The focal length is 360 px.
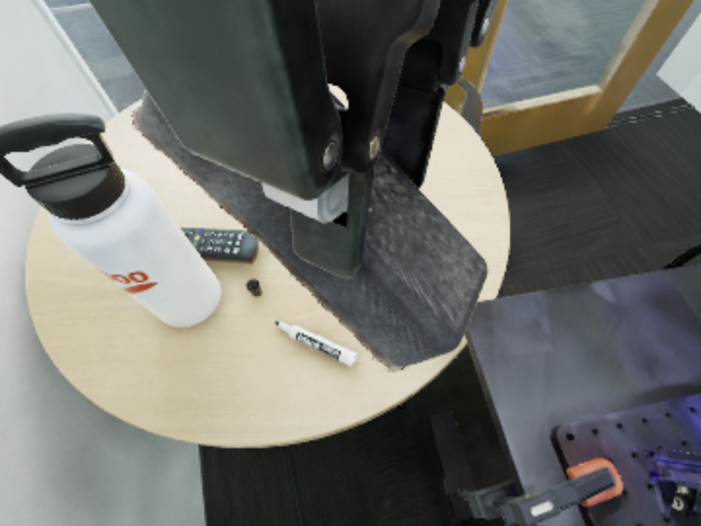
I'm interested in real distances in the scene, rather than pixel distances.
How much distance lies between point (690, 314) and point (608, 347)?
113 millimetres

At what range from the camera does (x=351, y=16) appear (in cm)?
6.3

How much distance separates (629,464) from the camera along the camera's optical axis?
30.7cm

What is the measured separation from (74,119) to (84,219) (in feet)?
0.264

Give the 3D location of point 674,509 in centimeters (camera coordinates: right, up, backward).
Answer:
(27.7, -21.1, -28.8)

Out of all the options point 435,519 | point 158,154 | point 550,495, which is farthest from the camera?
point 435,519

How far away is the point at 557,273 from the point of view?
1279 millimetres

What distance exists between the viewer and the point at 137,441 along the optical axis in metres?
0.730

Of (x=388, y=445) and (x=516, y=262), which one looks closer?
(x=388, y=445)

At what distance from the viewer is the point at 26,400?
1.646ft

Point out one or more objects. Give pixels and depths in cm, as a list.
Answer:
- white water bottle (137, 223): 34.0 cm
- white marker (343, 357): 44.7 cm

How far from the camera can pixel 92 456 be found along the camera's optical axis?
1.936ft

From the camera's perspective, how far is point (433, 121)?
0.395 ft

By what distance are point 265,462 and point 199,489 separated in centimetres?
17.7

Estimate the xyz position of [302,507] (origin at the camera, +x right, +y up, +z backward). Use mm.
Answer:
(-125, -653, -933)

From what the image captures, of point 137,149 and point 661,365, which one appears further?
point 137,149

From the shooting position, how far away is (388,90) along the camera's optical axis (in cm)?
7.1

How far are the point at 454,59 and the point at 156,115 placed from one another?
0.088 metres
